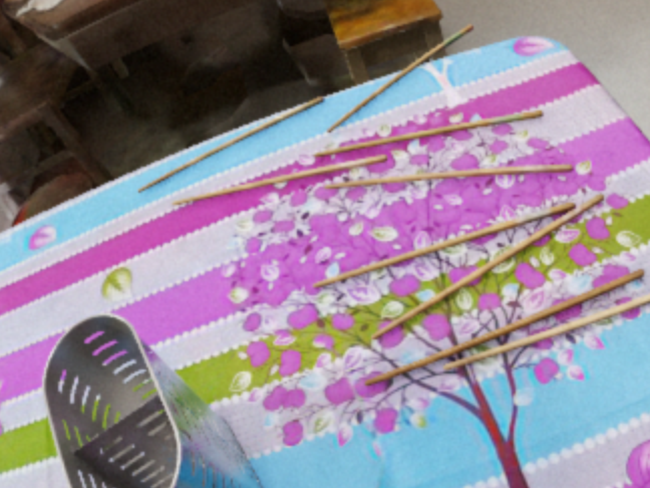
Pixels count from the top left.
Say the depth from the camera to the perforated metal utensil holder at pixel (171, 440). 37.6 cm
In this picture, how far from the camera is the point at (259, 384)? 47.7 cm
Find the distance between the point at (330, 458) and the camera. 42.0 cm
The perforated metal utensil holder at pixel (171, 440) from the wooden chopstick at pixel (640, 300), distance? 34.7 cm
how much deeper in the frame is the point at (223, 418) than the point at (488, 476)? 8.6 cm
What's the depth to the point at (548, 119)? 57.1 cm
